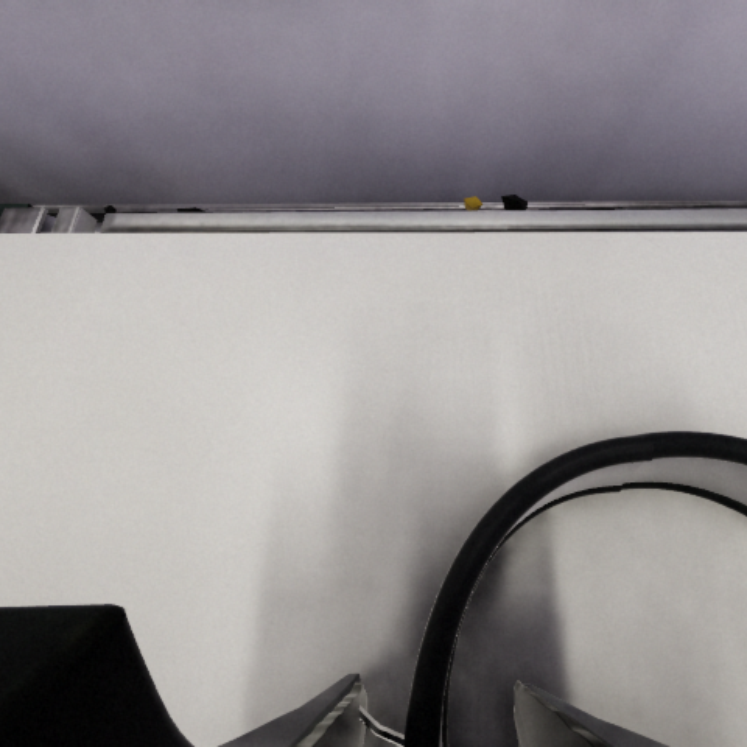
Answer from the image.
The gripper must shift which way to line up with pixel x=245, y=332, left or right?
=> Left
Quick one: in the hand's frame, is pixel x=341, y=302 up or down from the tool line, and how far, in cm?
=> 11 cm up
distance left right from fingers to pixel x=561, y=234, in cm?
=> 6 cm right
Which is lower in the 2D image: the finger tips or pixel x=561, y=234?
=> The finger tips
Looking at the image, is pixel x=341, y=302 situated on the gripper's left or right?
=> Left
